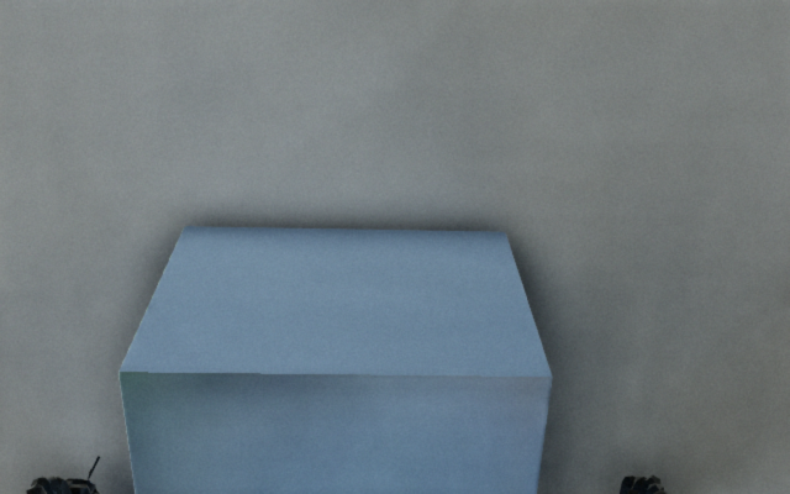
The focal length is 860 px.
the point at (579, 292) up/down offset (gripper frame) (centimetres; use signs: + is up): +2.6
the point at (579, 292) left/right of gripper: right
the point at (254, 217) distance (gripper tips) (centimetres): 3.8
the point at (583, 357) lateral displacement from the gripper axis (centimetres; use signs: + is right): +2.5
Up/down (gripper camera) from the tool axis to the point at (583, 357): up
